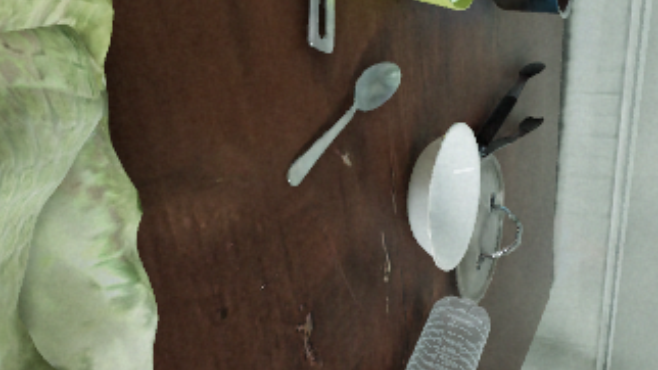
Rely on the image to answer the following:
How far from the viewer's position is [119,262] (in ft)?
0.69

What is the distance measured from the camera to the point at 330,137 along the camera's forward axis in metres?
0.37

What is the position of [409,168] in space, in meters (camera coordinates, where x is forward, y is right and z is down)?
(0.493, 0.076, -0.012)

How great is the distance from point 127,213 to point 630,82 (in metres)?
1.04

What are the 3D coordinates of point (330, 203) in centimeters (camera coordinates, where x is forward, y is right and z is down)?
(38.8, 0.5, 1.5)

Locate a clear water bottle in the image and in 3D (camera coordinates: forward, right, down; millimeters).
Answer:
(448,360), at (491, 114, 166)

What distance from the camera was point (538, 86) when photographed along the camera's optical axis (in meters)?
0.90

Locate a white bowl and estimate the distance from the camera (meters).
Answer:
[440, 164], 0.541 meters

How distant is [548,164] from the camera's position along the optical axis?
1.04 m

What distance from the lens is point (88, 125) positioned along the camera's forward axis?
0.20m

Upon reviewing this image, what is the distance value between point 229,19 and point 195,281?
13.2 cm

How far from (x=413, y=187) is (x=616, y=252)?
0.86m

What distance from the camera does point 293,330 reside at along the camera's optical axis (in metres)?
0.36

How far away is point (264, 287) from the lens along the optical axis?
13.18 inches

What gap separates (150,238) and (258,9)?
13.5cm

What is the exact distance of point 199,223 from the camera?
289 mm
